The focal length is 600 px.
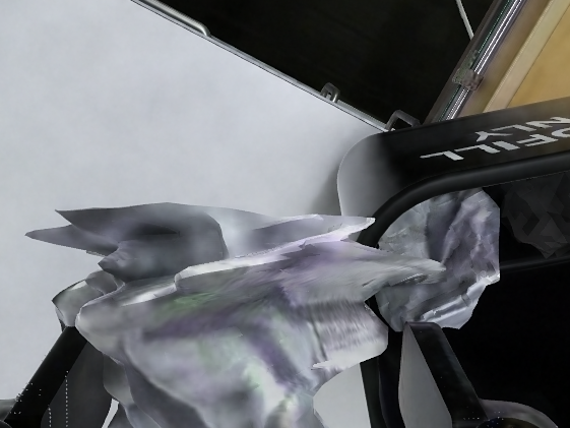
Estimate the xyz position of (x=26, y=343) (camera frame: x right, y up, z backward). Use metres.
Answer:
(-0.165, -0.082, -0.379)

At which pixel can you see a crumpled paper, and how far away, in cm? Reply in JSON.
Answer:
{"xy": [241, 381], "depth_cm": 9.2}

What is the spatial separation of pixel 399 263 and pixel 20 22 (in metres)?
0.284

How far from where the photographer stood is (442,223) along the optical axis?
11.94 inches

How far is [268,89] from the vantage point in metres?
0.339

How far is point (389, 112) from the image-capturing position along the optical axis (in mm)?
1190

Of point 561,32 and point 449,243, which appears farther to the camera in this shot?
point 561,32

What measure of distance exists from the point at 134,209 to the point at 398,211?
113 millimetres

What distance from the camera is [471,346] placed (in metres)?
0.308

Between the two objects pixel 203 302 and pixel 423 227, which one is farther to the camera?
pixel 423 227

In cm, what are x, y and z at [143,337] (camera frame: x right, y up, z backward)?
(-2.1, -1.8, -8.8)

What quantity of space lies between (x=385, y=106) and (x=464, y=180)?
1033 millimetres

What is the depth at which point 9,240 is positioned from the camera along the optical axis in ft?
1.180

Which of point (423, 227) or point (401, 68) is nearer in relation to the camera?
point (423, 227)

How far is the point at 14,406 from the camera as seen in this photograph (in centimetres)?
9.6

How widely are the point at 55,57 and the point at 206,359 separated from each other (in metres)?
0.285

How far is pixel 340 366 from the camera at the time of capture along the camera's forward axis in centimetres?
11.5

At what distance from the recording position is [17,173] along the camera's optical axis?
34.9 centimetres
